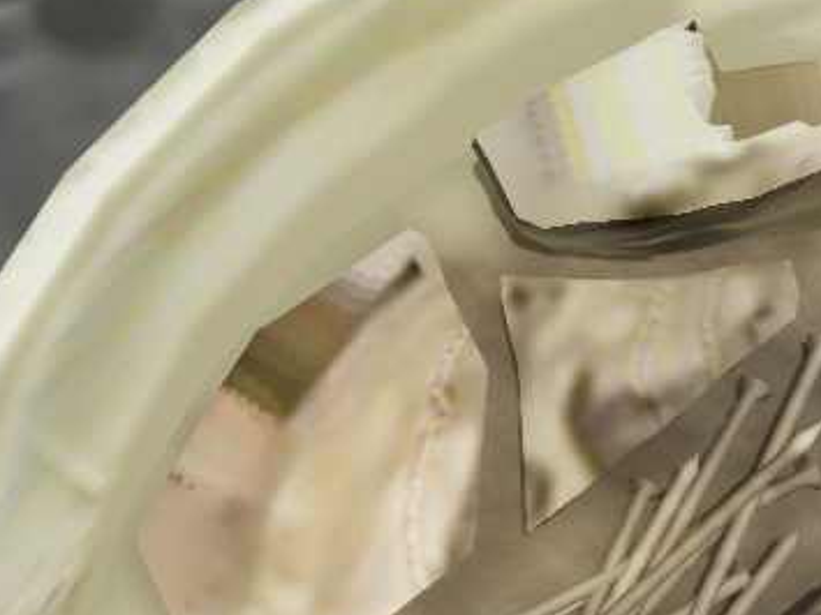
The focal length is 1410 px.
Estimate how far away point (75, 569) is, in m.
0.18
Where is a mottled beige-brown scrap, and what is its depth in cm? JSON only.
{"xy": [607, 331], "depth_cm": 20.1}
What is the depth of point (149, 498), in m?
0.20
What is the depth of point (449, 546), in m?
0.19
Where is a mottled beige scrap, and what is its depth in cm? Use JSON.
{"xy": [327, 415], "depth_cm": 19.4}
